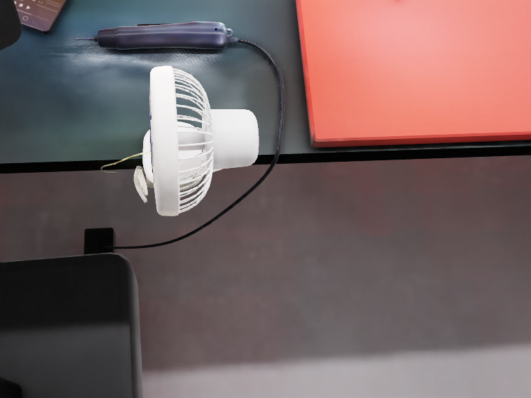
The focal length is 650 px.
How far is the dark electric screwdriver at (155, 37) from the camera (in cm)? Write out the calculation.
Physical span ~ 3.5 cm
Edge pixels: (155, 23), (155, 47)
Span in pixels = 47 - 23 = 24 px
Distance from the camera = focal length * physical span / span in pixels = 650 * 3.5 / 24 = 94.8 cm
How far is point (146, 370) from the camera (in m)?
1.522
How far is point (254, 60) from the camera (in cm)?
96.9
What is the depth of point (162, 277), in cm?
160.7
